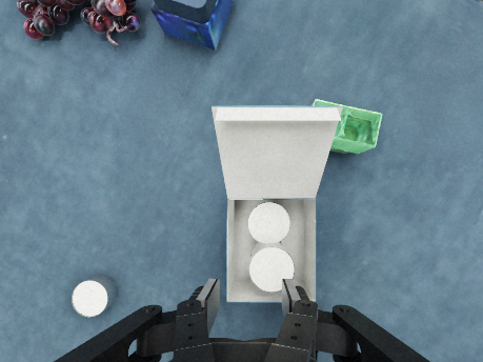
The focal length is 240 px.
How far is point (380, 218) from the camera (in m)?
0.265
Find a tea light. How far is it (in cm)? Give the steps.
Location: (265, 266)
Opposite edges: (254, 283), (287, 251)
Apparent size = sqrt((287 - 254)**2 + (283 - 251)**2) = 46 px
True size ~ 3.8 cm
Depth = focal length * true size / apparent size = 240 * 3.8 / 46 = 19.8 cm
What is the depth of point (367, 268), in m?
0.264
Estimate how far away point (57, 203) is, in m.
0.266
